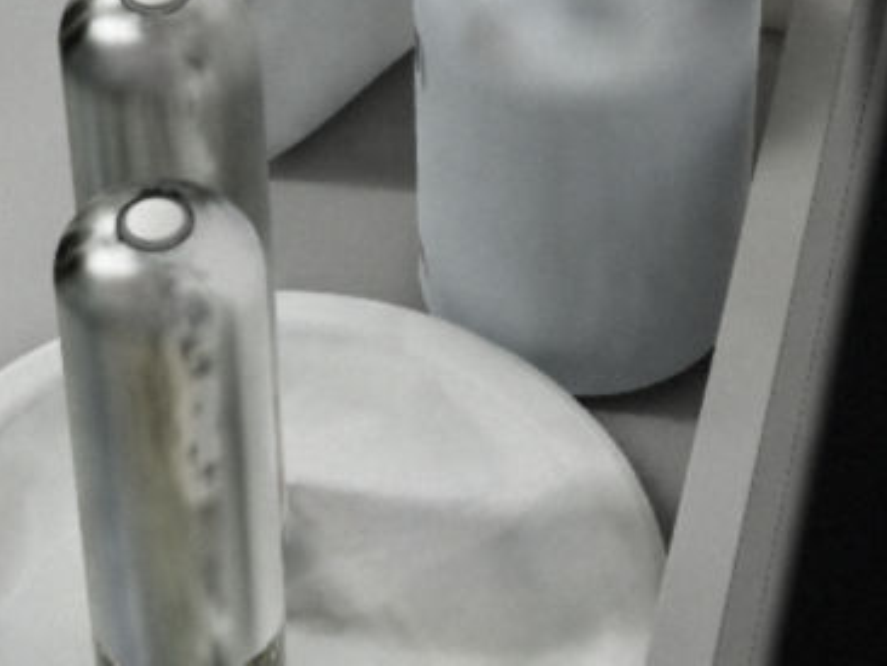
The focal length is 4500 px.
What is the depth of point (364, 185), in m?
1.386
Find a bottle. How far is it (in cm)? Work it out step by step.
Position in the image: (594, 78)
Edges: (416, 119), (753, 119)
Span in pixels = 753 − 416 = 337 px
Actual span ≈ 9.5 cm
Distance from the camera = focal length × actual span ÷ span in pixels = 4500 × 9.5 ÷ 337 = 126.9 cm
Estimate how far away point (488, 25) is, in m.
1.231
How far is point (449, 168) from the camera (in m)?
1.278
